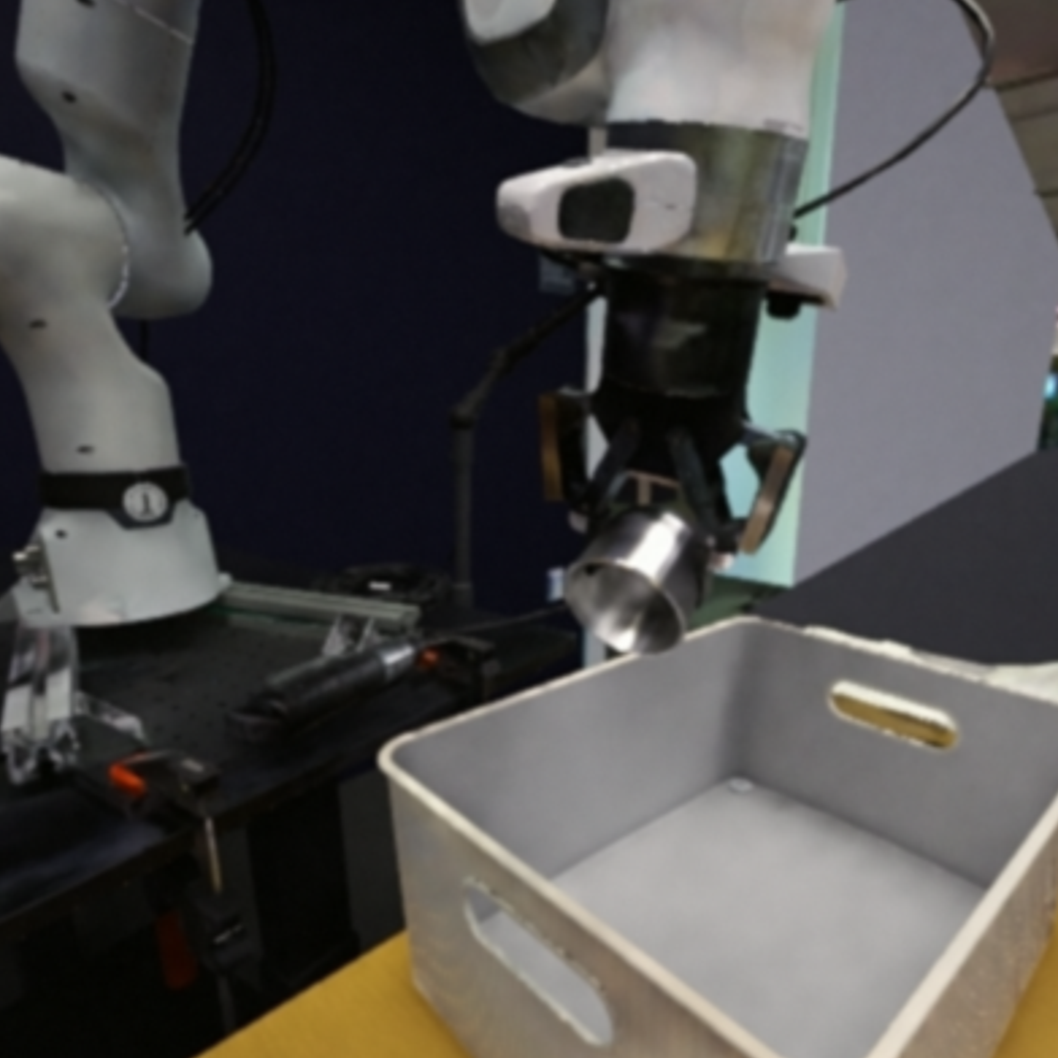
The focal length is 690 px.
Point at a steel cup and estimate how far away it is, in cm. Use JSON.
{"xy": [631, 591], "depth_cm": 43.7}
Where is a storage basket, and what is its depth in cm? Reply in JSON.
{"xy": [612, 869], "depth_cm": 53.8}
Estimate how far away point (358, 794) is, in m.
1.956
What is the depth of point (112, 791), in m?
0.455
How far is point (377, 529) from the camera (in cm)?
194.5
